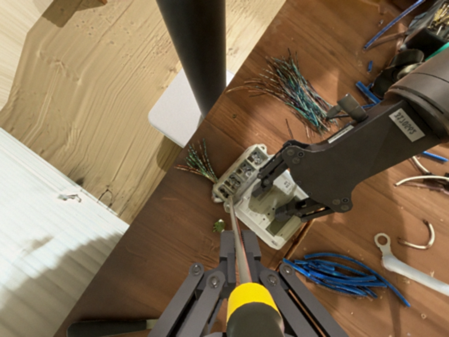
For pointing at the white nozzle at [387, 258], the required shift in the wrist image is down.
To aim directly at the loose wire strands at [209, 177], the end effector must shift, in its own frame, down.
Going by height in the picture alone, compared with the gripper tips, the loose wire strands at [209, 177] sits higher.
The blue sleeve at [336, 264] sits 9.5 inches from the gripper's fingertips.
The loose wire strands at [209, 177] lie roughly 5.3 inches from the fingertips.
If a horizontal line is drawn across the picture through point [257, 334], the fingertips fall above it.
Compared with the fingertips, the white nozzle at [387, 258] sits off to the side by 9.6 inches right.
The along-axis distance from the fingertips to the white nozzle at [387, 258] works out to 2.7 inches.
